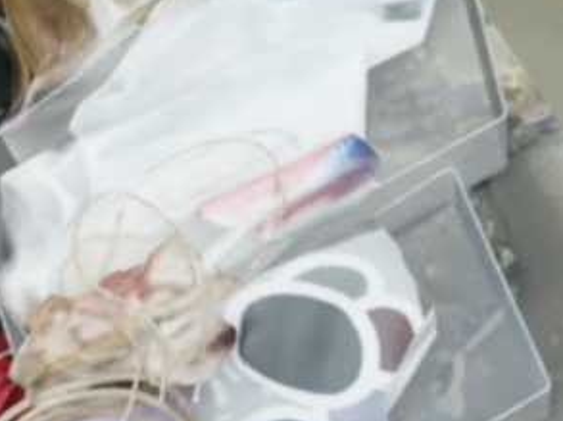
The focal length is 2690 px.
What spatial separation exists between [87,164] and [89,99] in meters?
0.029

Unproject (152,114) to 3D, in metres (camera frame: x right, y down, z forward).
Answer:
(-0.051, -0.038, 1.075)

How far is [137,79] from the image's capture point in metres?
1.056

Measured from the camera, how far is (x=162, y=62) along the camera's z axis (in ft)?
3.473

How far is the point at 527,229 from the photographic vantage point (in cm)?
110.1

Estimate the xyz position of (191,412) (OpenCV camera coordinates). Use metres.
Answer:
(-0.034, 0.077, 1.030)

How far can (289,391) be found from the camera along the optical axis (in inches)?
41.29

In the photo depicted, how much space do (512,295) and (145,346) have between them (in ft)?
0.524

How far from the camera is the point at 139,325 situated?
1027 mm

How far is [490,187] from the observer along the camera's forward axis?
1.108 meters

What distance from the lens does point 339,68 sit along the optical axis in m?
1.087

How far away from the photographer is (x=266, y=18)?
1.069 meters

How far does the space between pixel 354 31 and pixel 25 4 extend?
13.2 cm

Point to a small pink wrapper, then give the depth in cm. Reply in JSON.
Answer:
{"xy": [339, 172], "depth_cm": 104.3}
